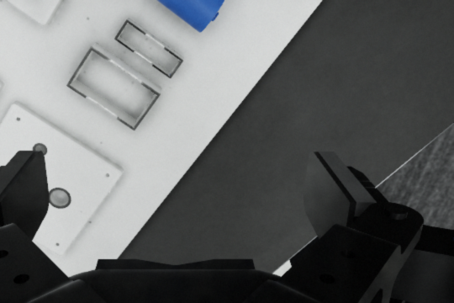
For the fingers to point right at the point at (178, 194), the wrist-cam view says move down.
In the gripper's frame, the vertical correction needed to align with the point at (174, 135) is 7.3 cm down.
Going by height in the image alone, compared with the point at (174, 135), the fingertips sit lower.
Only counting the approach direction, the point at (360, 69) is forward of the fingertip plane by 23.9 cm.
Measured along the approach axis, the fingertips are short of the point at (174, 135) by 23.6 cm.
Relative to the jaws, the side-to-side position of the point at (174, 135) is 0.4 cm to the left.
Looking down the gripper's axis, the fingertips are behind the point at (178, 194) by 24.3 cm.
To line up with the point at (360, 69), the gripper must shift right.
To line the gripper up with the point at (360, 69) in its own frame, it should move 15.4 cm to the right and 1.5 cm down.
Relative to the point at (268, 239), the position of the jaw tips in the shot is higher.
